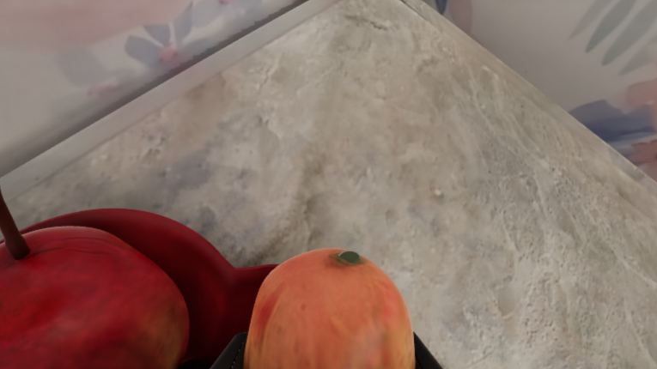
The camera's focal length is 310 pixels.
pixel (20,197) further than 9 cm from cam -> Yes.
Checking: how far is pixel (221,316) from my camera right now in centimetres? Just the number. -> 11.9
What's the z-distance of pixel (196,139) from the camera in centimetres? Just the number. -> 18.1
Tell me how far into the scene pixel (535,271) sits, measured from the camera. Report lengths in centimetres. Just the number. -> 18.7
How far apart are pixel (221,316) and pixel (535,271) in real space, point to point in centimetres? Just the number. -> 18.1
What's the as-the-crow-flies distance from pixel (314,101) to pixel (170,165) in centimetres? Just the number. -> 9.7
